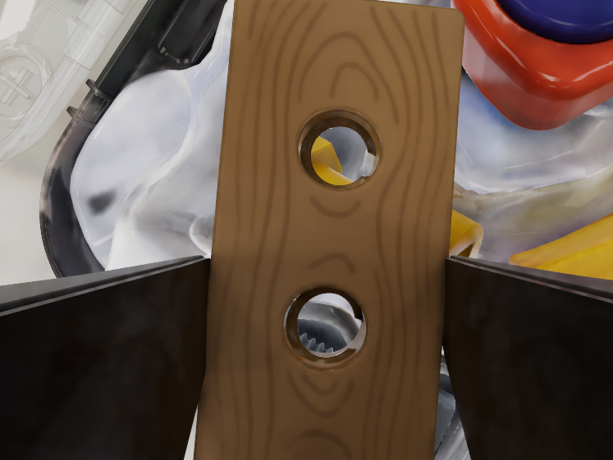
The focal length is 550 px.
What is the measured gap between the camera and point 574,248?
132mm

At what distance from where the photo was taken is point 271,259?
9.2 centimetres

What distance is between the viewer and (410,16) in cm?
9.5

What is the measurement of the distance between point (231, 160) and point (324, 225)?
0.019 meters

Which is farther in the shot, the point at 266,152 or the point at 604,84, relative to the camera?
the point at 604,84

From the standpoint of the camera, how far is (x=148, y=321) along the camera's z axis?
0.211 feet

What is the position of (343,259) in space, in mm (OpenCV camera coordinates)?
(6, 5, 93)

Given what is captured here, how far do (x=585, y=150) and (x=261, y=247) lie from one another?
9.8cm

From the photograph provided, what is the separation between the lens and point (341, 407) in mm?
92

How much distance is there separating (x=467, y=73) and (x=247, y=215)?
0.279ft

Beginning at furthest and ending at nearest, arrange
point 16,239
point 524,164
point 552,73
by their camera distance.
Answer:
point 16,239 > point 524,164 > point 552,73

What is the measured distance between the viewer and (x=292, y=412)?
0.092 metres

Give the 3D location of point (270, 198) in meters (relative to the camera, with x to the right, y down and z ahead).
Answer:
(-0.006, -0.005, 0.093)

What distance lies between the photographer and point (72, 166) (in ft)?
0.553

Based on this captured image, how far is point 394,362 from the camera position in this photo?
9.2 cm

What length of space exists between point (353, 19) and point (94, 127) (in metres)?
0.095

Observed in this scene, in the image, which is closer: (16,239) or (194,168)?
(194,168)

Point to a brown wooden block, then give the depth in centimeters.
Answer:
(284, 256), 9.2 centimeters
